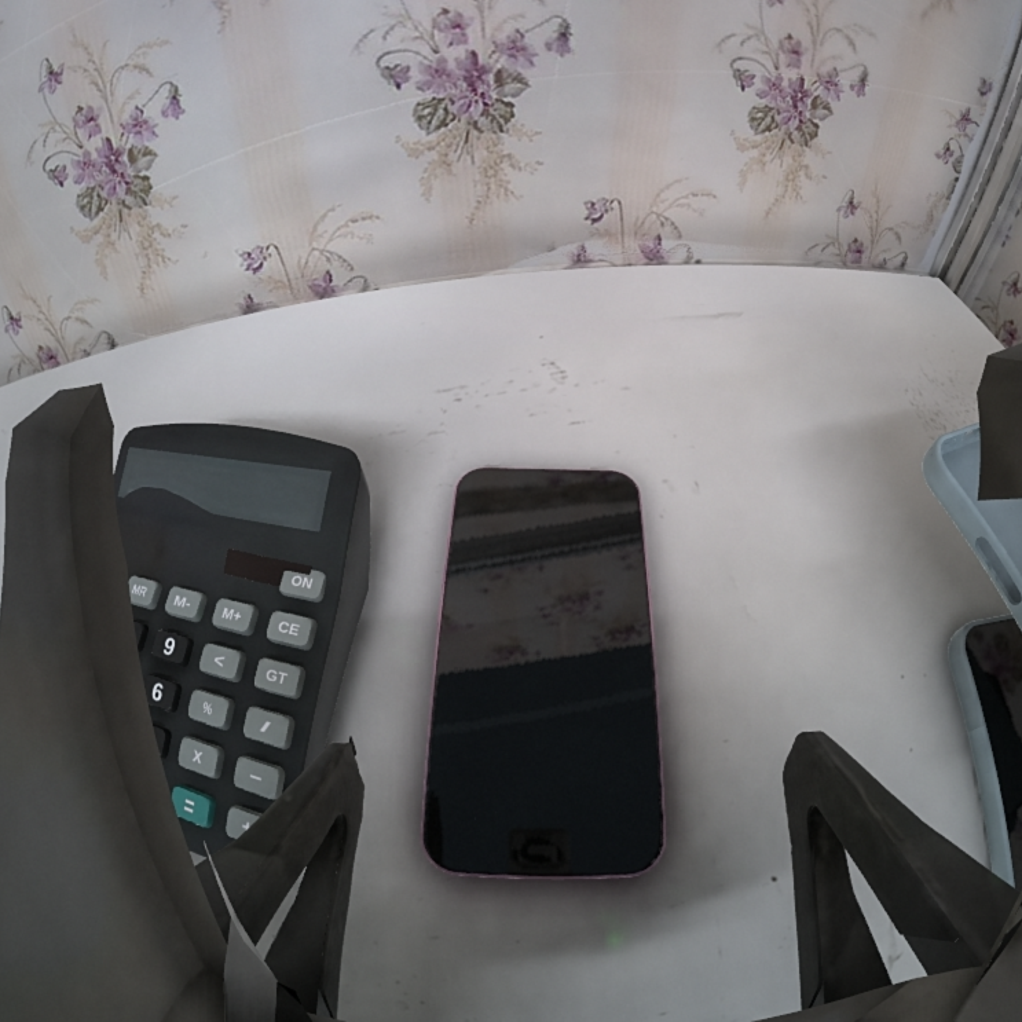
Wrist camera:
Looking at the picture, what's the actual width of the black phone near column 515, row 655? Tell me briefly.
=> Somewhere near 7.1 centimeters.
